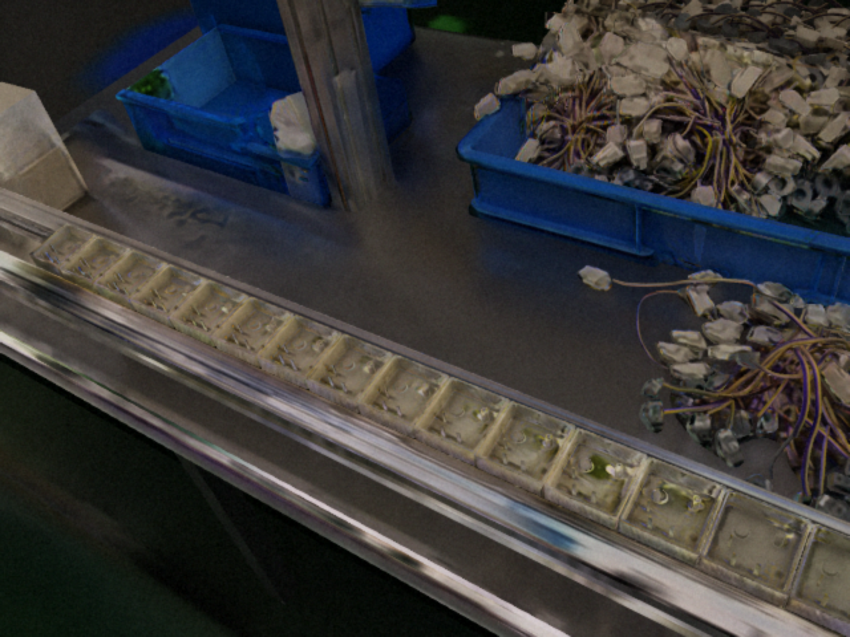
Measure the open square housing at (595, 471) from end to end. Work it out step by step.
Physical size ≈ 5.5 cm
Edge pixels: (578, 513), (609, 439)
Size in pixels = √((609 - 578)² + (513 - 439)²) = 80 px
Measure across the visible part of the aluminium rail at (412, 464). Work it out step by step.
Physical size ≈ 4.1 cm
Edge pixels: (399, 492), (422, 443)
Size in pixels = √((422 - 399)² + (492 - 443)²) = 54 px
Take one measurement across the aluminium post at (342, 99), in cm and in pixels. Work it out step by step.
Physical size ≈ 8.9 cm
Edge pixels: (306, 110), (377, 90)
Size in pixels = √((377 - 306)² + (110 - 90)²) = 74 px
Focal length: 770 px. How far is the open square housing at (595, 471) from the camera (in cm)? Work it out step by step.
Depth = focal length × physical size / size in pixels = 770 × 5.5 / 80 = 52.9 cm
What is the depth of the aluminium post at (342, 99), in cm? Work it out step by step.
Depth = focal length × physical size / size in pixels = 770 × 8.9 / 74 = 92.6 cm
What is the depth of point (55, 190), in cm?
103.6
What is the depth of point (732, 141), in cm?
77.8
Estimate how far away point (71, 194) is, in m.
1.057
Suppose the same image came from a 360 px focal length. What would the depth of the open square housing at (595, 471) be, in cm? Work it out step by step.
Depth = focal length × physical size / size in pixels = 360 × 5.5 / 80 = 24.8 cm
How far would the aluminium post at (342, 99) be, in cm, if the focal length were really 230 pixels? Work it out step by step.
Depth = focal length × physical size / size in pixels = 230 × 8.9 / 74 = 27.7 cm
